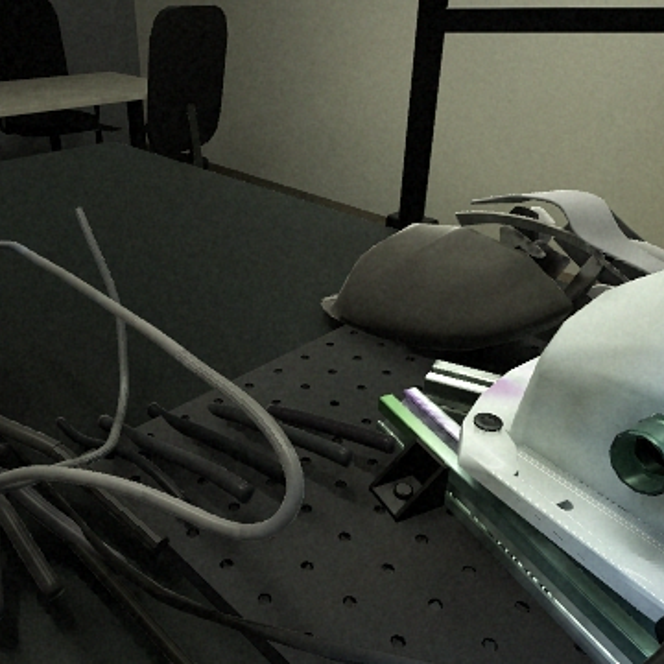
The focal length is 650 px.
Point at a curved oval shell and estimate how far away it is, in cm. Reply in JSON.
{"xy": [426, 266], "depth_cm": 43.8}
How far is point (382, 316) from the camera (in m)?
0.457
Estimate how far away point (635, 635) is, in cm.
23.1
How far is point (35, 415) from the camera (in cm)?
41.1
